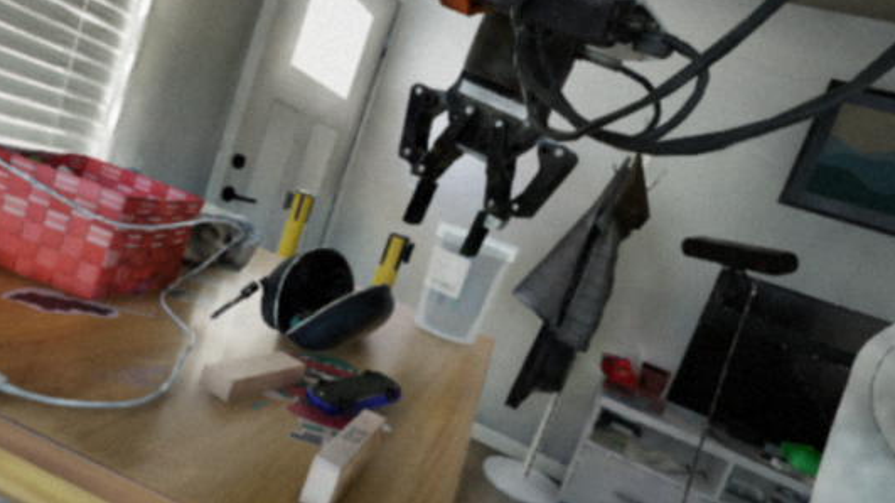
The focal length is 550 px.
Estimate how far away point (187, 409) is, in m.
0.31
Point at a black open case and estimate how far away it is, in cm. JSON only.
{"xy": [331, 272], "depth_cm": 60.7}
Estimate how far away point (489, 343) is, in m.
0.77
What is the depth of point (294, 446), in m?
0.31
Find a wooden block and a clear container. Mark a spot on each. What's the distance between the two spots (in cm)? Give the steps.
Wooden block: pixel (273, 367), depth ≈ 37.5 cm
Clear container: pixel (454, 294), depth ≈ 68.7 cm
Difference in the image plane ≈ 15.0 cm
Depth difference = 68.7 - 37.5 = 31.2 cm
Straight-line distance = sqrt(difference in the image plane^2 + depth difference^2) = sqrt(15.0^2 + 31.2^2) = 34.6 cm
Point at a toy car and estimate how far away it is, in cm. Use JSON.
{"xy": [381, 392], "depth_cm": 38.7}
